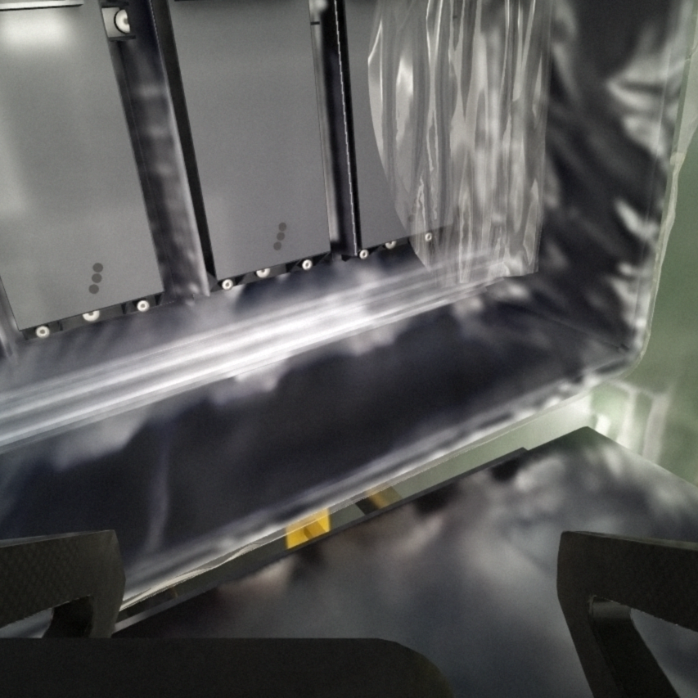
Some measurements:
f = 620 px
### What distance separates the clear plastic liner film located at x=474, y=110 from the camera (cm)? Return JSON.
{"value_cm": 38.8}

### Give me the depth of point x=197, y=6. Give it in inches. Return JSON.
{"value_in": 12.4}

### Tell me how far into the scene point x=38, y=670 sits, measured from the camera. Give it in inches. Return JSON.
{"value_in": 1.4}

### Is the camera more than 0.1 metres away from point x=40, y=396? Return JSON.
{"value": true}

